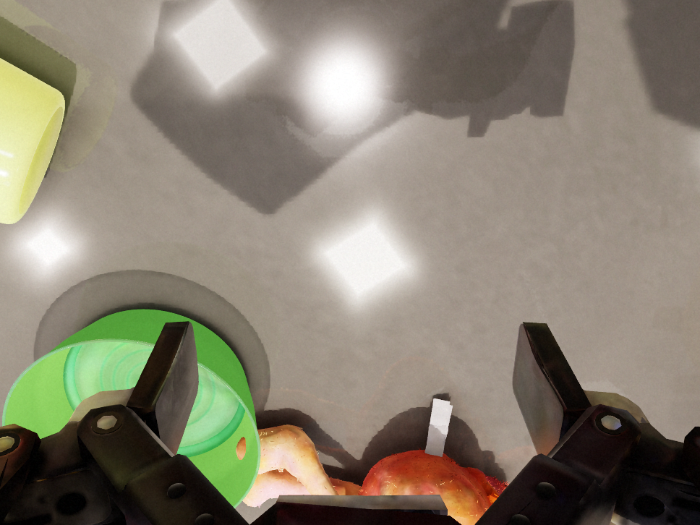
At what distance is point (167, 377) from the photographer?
15.0cm

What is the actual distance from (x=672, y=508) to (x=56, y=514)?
120mm

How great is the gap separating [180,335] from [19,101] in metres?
0.132

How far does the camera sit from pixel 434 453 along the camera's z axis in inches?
13.56

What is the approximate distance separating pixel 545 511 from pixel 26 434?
0.318 feet

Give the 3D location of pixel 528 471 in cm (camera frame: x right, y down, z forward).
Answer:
(3.1, 3.6, 11.5)

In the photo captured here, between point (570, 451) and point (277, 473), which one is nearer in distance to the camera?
point (570, 451)

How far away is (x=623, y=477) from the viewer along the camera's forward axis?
12.5 cm

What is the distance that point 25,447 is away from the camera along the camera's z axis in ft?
0.413

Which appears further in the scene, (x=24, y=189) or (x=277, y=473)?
(x=277, y=473)

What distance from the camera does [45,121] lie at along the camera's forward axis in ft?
0.804

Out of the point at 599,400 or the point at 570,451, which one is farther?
the point at 599,400

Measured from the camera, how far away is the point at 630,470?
0.129m

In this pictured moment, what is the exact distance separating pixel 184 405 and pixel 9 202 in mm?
131

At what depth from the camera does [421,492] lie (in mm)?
314

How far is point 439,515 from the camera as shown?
11.5cm

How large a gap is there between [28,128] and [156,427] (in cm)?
14.8

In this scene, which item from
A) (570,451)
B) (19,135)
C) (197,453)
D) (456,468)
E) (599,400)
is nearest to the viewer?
(570,451)

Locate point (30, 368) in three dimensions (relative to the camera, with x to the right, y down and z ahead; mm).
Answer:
(-139, 46, 288)

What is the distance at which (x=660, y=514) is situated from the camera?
0.130 meters

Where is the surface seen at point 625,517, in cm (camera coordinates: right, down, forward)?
(5.5, 5.1, 13.4)

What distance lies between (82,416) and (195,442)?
0.776ft

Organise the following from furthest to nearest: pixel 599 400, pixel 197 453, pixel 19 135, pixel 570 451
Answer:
1. pixel 197 453
2. pixel 19 135
3. pixel 599 400
4. pixel 570 451
